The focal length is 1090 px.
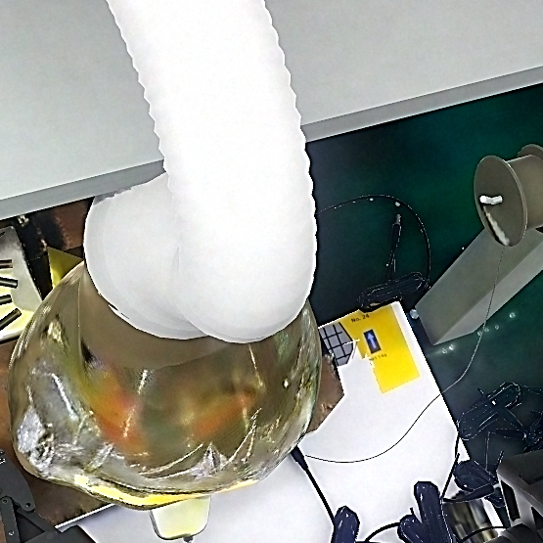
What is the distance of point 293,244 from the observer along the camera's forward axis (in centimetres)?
44.3

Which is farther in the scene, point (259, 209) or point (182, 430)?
point (182, 430)

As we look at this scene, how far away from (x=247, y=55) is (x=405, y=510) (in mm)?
611

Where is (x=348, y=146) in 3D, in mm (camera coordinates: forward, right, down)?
(1083, 77, -123)

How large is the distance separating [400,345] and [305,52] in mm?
500

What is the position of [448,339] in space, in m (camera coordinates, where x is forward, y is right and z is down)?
(1.015, 0.167, 0.064)

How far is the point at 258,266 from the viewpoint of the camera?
1.438ft

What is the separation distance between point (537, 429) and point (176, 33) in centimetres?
67.3

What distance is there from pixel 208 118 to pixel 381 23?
0.179 meters

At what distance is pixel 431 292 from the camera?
98.2 cm

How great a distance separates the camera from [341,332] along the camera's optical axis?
99.7 cm

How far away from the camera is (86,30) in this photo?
1.731 ft

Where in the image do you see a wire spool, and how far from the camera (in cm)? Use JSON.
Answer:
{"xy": [529, 199], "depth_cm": 60.7}

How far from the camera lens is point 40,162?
1.630 ft

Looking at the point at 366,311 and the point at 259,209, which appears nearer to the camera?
the point at 259,209

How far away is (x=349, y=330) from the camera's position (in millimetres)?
999

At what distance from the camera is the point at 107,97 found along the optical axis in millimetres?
516

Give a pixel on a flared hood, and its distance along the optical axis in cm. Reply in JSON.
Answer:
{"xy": [245, 413], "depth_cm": 63.7}
